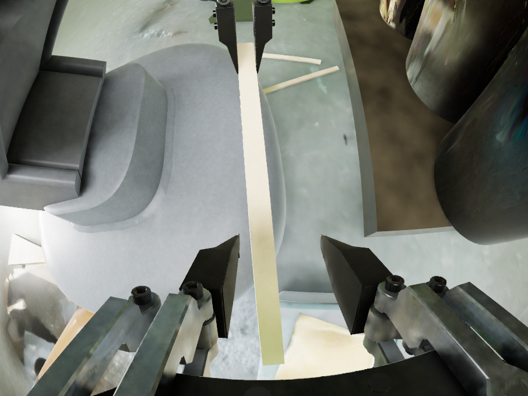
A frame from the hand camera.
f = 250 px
1. Jaw opening for the pale wooden slat at pixel (264, 247) (cm)?
1.5 centimetres
2. Could you estimate how far the pale wooden slat at pixel (264, 247) is from the camera?
Options: 27.5 centimetres | 14.9 centimetres
14.9 centimetres
